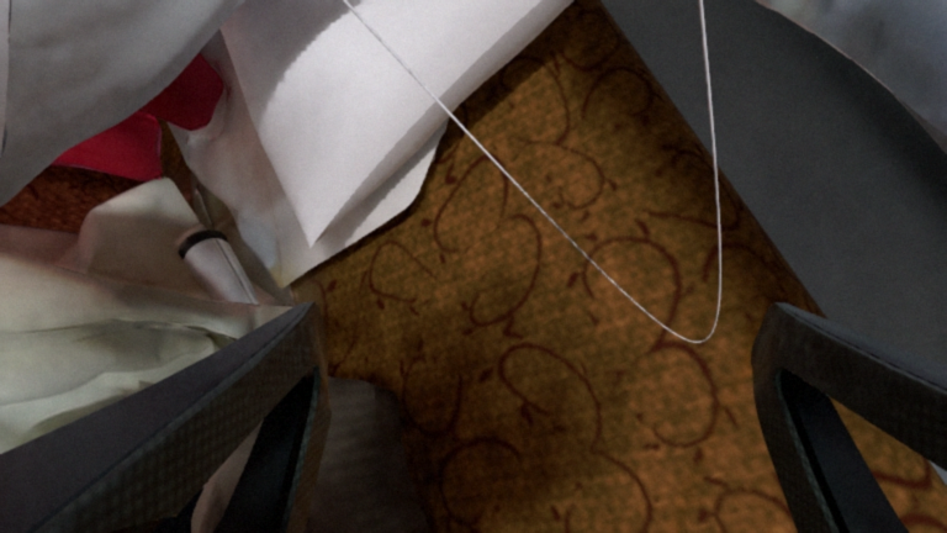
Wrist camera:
> How far is the white cylinder laterally from where the fingertips are, in mm?
left 250
> how far in front of the tool tip is the white cylinder, along the approach
Report lengths in mm. Leave out the unit.
305
> Tool tip moves 40 mm along its heading. Still short of the point at (899, 43) afterwards? (Y/N)
Y
> How far apart are the jaw tips and the point at (395, 142), in mm? Leave out the unit.
235
> How distant is the point at (32, 170) from the gripper fingertips, in mm? Leave out the unit.
256
> Quick one: lateral offset from the jaws to the point at (899, 43), in mm?
right 91
